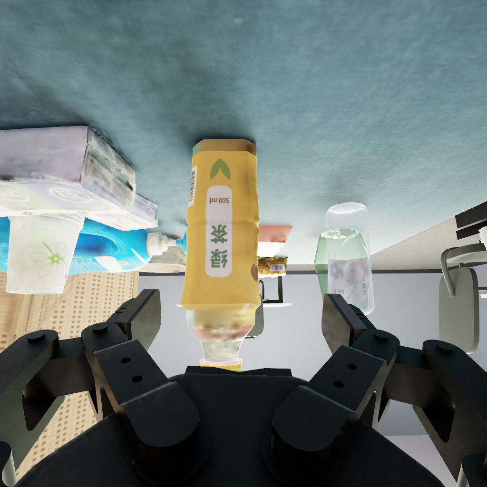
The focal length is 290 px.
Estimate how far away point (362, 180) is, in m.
0.327
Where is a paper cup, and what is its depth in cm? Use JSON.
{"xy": [43, 262], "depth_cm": 31.6}
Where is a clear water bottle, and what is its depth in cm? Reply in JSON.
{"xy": [351, 225], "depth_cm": 37.8}
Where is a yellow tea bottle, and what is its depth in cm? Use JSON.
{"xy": [228, 248], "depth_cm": 21.9}
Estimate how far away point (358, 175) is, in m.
0.316
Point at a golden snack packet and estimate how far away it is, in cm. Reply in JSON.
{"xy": [277, 264], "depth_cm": 74.6}
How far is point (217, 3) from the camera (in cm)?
13.9
